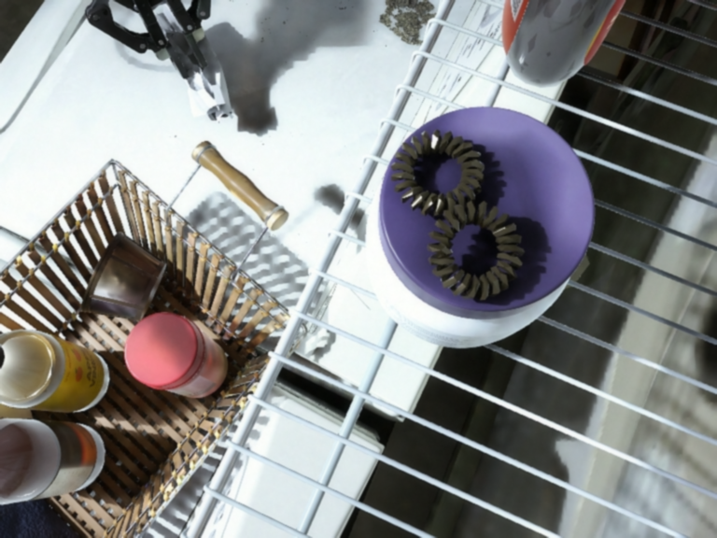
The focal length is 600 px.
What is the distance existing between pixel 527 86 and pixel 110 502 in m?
0.561

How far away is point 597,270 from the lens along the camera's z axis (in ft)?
3.436

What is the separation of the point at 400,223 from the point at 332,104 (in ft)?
1.610

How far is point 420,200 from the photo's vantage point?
0.239m

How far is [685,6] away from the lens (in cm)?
118.5

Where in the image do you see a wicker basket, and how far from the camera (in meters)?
(217, 166), 0.541 meters

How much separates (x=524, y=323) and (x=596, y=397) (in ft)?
1.968

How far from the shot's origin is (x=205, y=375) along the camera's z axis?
54.6 cm

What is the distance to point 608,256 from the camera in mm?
1020

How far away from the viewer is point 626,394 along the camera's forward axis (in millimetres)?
701

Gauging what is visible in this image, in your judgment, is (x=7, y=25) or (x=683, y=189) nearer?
(x=683, y=189)

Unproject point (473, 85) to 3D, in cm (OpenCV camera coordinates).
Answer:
(10.9, -17.4, 56.9)

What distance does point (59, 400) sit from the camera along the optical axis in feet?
1.718

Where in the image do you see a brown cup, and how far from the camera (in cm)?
(130, 297), 57.3 cm

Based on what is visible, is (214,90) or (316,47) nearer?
(214,90)

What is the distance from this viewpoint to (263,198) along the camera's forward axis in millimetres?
532

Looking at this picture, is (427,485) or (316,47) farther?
(427,485)

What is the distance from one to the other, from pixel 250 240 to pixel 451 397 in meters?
0.944

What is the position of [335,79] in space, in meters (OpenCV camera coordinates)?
(-0.027, -0.224, 0.711)
